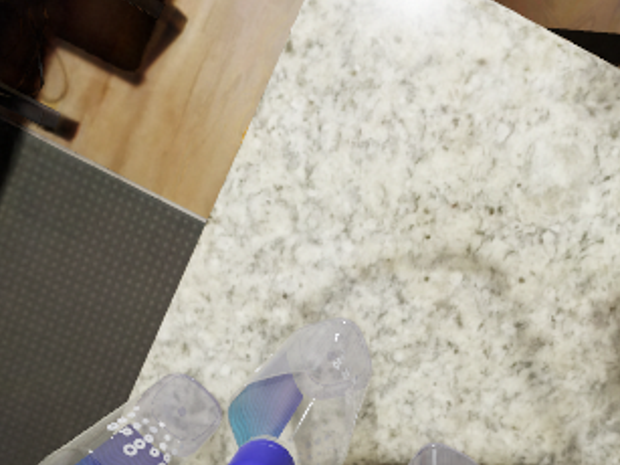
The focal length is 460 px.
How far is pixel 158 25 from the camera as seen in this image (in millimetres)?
1316

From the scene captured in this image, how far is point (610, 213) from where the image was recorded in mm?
311

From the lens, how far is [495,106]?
328 mm

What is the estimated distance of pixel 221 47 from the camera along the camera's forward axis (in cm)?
127.9

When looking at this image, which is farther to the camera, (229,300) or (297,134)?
(229,300)

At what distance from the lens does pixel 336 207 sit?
36.7 cm

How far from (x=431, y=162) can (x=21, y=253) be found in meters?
1.423

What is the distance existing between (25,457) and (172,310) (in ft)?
4.833

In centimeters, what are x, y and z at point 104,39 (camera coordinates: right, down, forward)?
(-48.3, -47.7, 135.7)

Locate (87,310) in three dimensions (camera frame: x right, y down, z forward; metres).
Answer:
(-0.583, 0.226, 1.450)

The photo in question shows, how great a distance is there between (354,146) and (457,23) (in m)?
0.116

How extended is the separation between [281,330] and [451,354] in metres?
0.141

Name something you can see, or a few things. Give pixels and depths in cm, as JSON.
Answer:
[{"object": "water bottle", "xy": [338, 366], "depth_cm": 28.0}]

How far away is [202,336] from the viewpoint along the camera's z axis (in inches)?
16.03

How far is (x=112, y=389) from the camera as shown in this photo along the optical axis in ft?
4.782

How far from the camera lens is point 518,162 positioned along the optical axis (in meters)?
0.327
